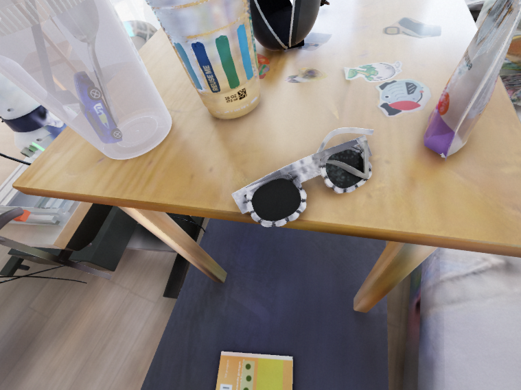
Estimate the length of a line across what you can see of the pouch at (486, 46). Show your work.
Real size ≈ 2.2 cm
Edge pixels: (472, 39), (505, 57)
Size in the image = √((505 - 472)² + (57 - 39)²) = 38 px
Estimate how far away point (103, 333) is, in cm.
109.0
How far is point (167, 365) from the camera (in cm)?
61.5
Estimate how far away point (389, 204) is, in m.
0.17
